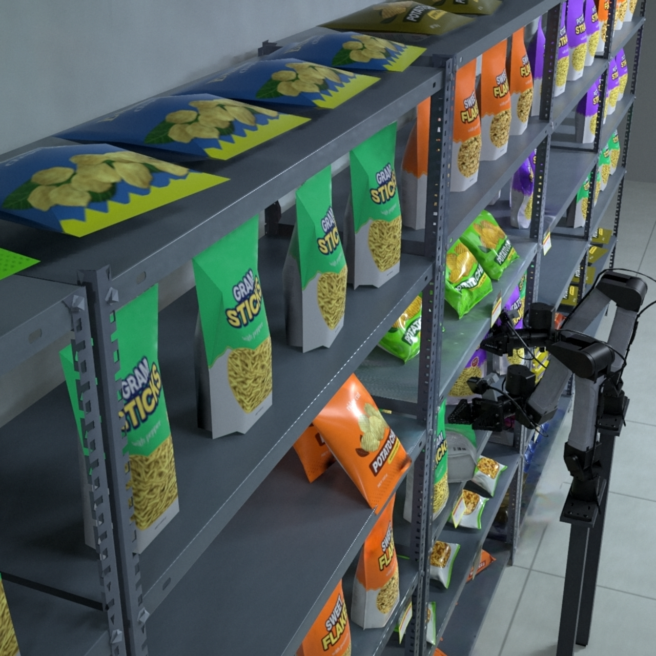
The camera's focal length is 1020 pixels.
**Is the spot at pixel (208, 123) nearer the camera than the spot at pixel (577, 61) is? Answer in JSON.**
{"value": true}

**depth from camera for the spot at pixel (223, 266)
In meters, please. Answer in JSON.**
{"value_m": 1.35}

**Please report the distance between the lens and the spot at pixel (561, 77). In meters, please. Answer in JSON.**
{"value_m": 3.35}

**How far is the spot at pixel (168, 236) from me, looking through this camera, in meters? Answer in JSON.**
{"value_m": 1.07}

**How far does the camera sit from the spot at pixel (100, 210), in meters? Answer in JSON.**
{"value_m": 1.00}

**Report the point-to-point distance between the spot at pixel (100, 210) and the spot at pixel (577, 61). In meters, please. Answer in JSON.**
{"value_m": 2.91}

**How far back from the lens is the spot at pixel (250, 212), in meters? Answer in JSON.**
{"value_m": 1.21}

